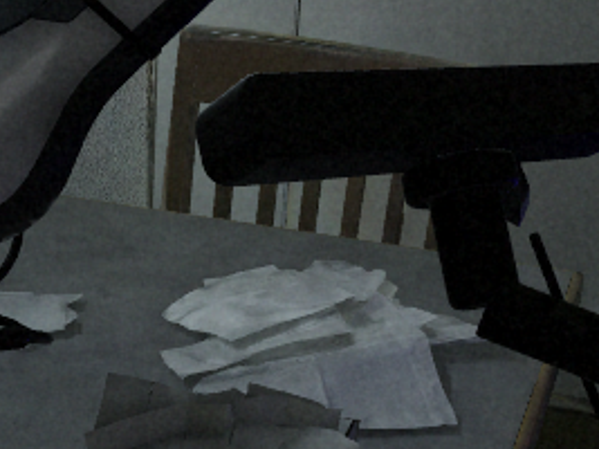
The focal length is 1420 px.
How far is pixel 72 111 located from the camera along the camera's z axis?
1.934 ft

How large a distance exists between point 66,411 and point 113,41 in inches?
22.24

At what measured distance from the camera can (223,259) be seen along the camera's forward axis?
4.774ft

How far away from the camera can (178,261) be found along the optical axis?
1441mm

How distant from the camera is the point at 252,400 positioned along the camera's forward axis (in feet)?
2.47

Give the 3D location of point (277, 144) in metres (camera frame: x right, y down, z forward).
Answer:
(-0.007, -0.024, 0.439)

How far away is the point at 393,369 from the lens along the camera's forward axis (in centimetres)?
115.5

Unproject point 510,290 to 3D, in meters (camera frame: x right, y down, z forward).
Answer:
(0.070, 0.022, 0.467)

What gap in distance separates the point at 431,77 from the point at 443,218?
4.8 centimetres

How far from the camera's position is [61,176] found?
60.3 centimetres

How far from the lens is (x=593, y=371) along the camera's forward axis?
18.18 inches

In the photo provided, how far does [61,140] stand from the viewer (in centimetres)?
59.2
